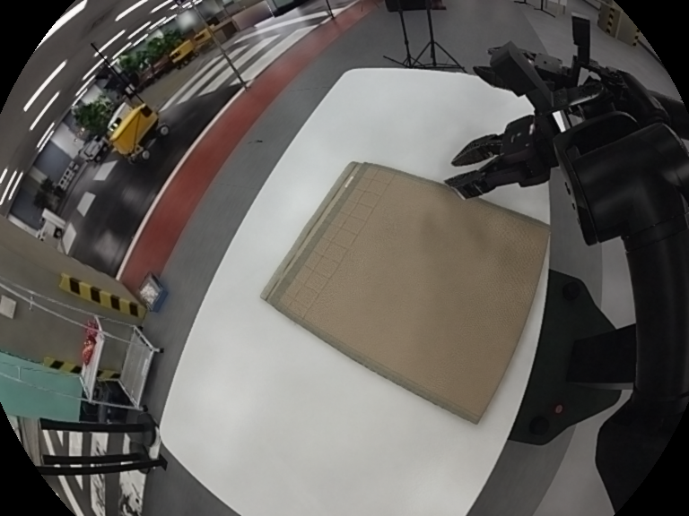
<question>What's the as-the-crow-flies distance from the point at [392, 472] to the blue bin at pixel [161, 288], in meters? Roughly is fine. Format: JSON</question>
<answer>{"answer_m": 1.95}</answer>
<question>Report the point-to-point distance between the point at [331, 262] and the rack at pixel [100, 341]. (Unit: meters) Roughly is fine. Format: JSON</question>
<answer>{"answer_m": 1.74}</answer>
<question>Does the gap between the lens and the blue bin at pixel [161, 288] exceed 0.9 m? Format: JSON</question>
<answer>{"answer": true}</answer>
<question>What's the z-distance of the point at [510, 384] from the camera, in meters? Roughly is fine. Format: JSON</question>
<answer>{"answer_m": 0.28}</answer>
